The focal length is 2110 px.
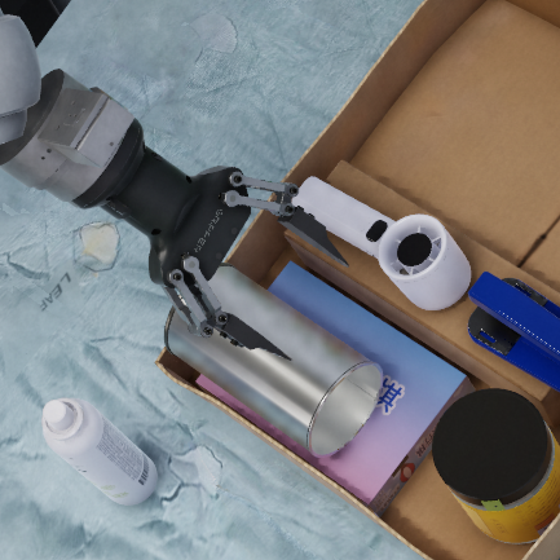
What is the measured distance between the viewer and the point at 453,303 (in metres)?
1.59

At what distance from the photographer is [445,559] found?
1585 mm

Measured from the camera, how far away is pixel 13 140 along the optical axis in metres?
1.37

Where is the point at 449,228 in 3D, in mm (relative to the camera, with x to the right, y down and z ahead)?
(131, -40, 1628)

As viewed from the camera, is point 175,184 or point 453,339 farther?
point 453,339

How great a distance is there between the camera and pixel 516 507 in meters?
1.50

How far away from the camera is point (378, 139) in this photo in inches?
68.95

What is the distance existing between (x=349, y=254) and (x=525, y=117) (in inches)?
7.78

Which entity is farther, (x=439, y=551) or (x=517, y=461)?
(x=439, y=551)

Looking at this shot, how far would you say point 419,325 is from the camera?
5.285 feet

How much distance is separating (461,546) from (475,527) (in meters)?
0.02

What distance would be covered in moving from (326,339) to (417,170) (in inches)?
8.52

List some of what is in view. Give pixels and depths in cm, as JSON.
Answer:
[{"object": "white handheld fan", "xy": [415, 241], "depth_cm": 157.3}, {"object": "blue stapler", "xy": [532, 317], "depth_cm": 152.1}, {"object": "white bottle", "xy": [96, 450], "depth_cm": 157.4}]

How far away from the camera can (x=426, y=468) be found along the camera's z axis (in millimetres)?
1620

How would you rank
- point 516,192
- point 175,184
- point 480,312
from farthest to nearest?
1. point 516,192
2. point 480,312
3. point 175,184

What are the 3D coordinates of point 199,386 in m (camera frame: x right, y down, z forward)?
(-0.064, 0.084, 1.676)

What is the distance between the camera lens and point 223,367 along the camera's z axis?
1.59 meters

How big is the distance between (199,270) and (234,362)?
0.651ft
